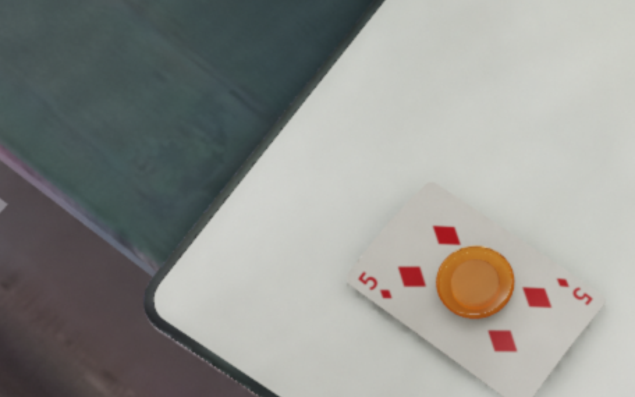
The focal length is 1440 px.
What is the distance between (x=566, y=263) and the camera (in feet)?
1.833

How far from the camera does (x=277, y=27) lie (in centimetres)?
62.9

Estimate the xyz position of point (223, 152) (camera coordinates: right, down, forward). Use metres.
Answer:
(-0.039, -0.019, 0.606)

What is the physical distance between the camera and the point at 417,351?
552 mm

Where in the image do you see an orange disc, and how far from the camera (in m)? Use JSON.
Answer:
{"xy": [481, 269], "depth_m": 0.547}

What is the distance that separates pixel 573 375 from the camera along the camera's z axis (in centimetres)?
53.9

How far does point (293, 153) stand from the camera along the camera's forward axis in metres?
0.596

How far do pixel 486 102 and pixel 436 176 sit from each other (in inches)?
1.54

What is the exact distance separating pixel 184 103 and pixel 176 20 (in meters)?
0.042

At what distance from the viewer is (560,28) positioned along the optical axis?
60.4cm

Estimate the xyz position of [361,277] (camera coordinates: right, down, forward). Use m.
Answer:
(0.017, 0.031, 0.564)

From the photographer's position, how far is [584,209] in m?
0.567

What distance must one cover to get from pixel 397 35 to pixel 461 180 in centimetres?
7.4

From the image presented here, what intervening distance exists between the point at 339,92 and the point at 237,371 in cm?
12.6

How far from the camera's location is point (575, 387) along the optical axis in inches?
21.14
